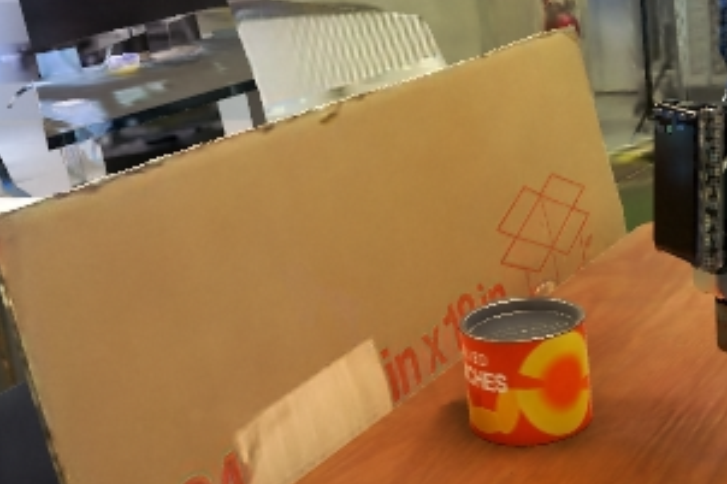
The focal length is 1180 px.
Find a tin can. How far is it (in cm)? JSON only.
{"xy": [511, 403], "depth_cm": 58.7}
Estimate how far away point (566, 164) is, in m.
0.96
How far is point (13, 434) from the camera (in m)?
0.92
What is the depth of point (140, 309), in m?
0.55
